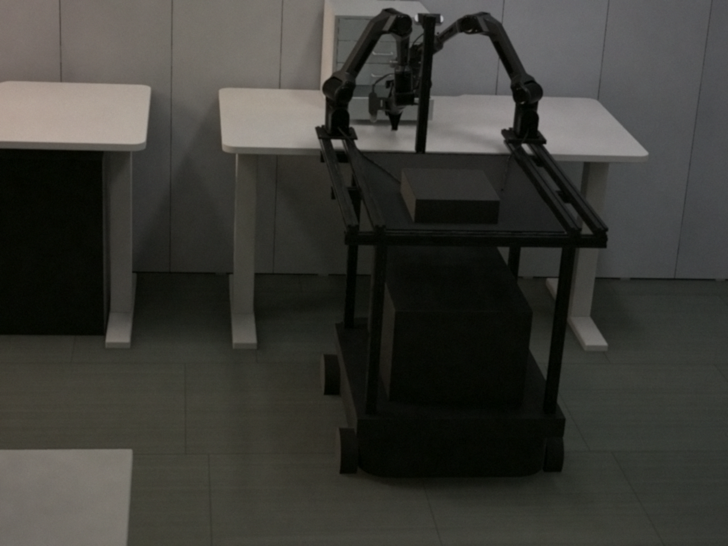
Less than 6 m from the camera: is that where the spot at pixel column 75, row 413 is? (Y/N)
Y
Kindly provide the distance between the spot at pixel column 360, row 150 and the spot at pixel column 94, row 46. [m] Round it. Answer in a sentence.
distance from the spot at pixel column 360, row 150 to the spot at pixel column 94, row 46 is roughly 1.1 m
quick q: the spot at pixel column 360, row 150 under 6 m from the cam? (Y/N)
Y
Which one is closer up, the spot at pixel column 424, row 362 or the spot at pixel column 123, row 341? Answer in a sentence.
Measured from the camera, the closer of the spot at pixel column 424, row 362 and the spot at pixel column 123, row 341 is the spot at pixel column 424, row 362.
Estimate the real-world distance between the spot at pixel column 531, row 222 and the spot at pixel column 424, row 362. [m] Round it. Answer in a sentence.
Measured point to point, the spot at pixel column 531, row 222 and the spot at pixel column 424, row 362 are 0.5 m apart.
Check which of the spot at pixel column 94, row 46 and the spot at pixel column 375, row 447 is farther from the camera. Answer in a sentence.
Comparing the spot at pixel column 375, row 447 and the spot at pixel column 94, row 46, the more distant object is the spot at pixel column 94, row 46.
Give me the range from the camera to the spot at pixel column 531, row 222. [m] Round it. Answer in a sentence.
The spot at pixel column 531, row 222 has a depth from the camera of 3.9 m.
